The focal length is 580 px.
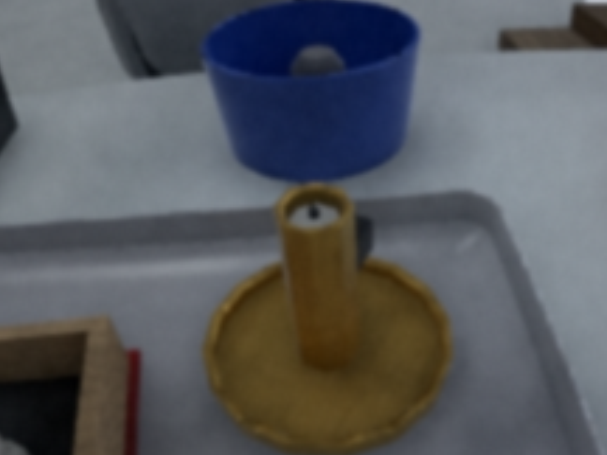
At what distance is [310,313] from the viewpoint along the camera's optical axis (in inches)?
7.56

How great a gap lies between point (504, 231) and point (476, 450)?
93mm

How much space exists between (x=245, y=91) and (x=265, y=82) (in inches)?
0.57

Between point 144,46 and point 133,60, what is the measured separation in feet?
0.28

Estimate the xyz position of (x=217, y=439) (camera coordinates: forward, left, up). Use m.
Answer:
(0.197, 0.031, -0.076)

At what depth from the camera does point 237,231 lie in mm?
264

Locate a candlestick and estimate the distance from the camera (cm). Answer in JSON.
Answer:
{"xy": [333, 318], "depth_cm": 19.4}

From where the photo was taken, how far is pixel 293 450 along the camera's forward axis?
0.610ft

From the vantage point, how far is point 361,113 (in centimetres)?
28.7

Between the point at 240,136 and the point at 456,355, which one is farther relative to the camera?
the point at 240,136

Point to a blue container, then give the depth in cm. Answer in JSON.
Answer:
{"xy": [271, 141], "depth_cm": 29.9}

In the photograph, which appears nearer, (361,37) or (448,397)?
(448,397)

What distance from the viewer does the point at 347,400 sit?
7.94 inches

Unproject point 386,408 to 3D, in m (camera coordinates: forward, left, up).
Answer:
(0.197, -0.029, -0.064)

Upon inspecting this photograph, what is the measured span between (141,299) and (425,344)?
0.410 feet

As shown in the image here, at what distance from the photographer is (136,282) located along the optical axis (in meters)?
0.26

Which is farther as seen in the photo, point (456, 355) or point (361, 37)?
point (361, 37)

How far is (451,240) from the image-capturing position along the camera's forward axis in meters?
0.26

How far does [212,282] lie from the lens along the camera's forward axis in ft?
0.84
